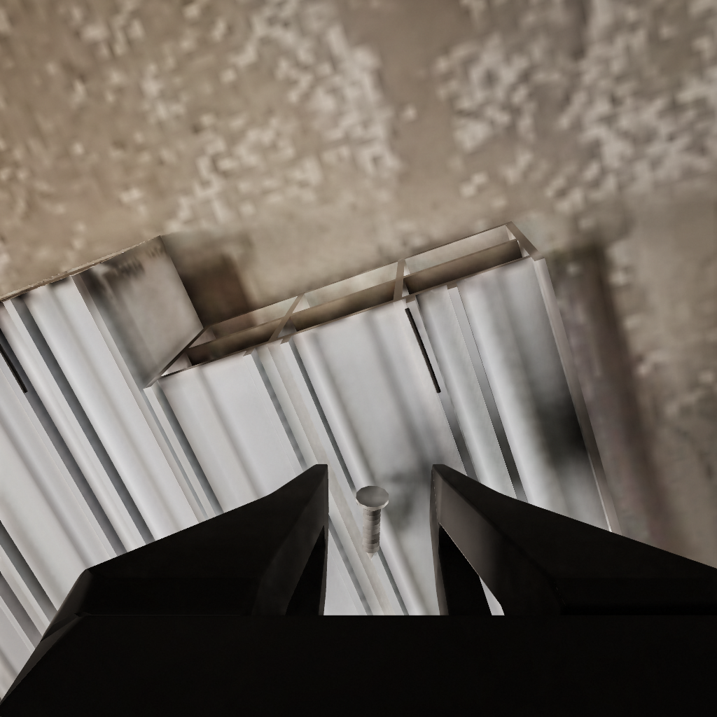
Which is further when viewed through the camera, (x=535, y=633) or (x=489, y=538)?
(x=489, y=538)

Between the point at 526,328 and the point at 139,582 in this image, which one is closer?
the point at 139,582

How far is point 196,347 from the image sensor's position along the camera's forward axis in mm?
163

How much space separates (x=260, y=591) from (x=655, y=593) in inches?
1.49

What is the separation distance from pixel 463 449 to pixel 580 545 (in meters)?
0.067

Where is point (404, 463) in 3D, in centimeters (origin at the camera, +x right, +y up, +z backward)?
(1.1, -2.4, -14.8)

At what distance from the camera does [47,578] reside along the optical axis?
0.170m

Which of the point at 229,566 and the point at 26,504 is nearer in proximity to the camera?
the point at 229,566

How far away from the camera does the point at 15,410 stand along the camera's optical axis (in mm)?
153

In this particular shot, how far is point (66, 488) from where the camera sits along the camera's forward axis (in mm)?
159

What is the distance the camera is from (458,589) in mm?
119

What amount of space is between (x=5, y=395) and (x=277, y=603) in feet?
0.358

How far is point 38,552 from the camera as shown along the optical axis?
167 millimetres

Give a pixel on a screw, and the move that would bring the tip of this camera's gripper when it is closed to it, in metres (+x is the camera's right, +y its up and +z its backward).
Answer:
(378,499), offset (0.000, -0.003, -0.004)

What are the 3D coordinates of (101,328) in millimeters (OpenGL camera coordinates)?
(-56, 7, -139)

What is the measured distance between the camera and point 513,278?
0.429 ft

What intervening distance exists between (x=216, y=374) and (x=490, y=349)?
0.061 meters

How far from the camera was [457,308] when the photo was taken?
130 mm
